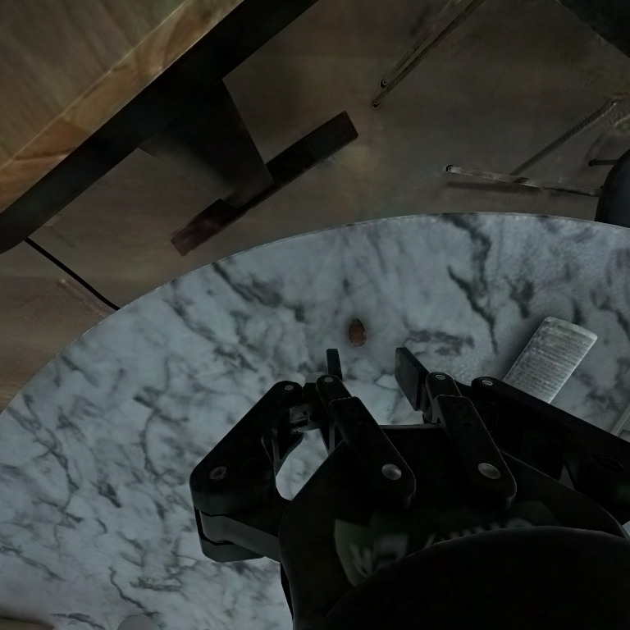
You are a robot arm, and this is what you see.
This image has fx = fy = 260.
Q: Along the viewing direction, how far away is the spot at <591, 527>? Reply in plain English.
A: It's 6.0 cm away.
Q: Along the viewing direction, how far away is the spot at <20, 135>? Reply in plain English.
A: It's 18.8 cm away.
Q: Along the viewing direction, how far away is the almond located at <354, 327>? Reply in plain English.
A: It's 18.7 cm away.
Q: Along the viewing direction, how far away is the spot at <247, 307>? Reply in plain English.
A: It's 19.1 cm away.
Q: Along the viewing direction, how far away is the spot at <212, 490>? Reply in plain English.
A: It's 6.9 cm away.
Q: Along the viewing direction, how far away is the spot at <525, 390>? Reply in plain English.
A: It's 17.9 cm away.
Q: Out of the spot at <312, 448> and the spot at <165, 157>, which is closer in? Reply in plain English.
A: The spot at <312, 448> is nearer.
Q: Quick check: how far is the spot at <312, 448> from the spot at <525, 390>? Reply in plain English.
A: About 16.5 cm apart.
